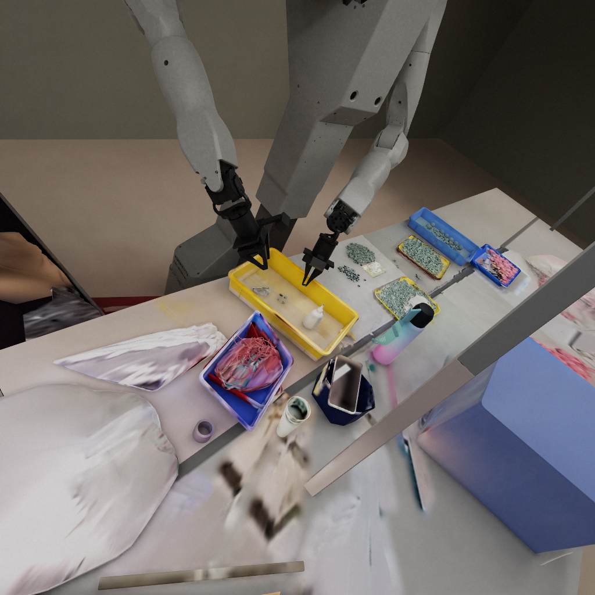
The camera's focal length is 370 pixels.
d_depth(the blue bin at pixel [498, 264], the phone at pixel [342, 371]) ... 103.8 cm.
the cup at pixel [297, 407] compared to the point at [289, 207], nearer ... The cup at pixel [297, 407].
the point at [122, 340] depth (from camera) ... 85.8 cm.
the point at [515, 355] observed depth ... 103.4 cm.
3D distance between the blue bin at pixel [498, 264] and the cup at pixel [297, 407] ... 165.1 cm.
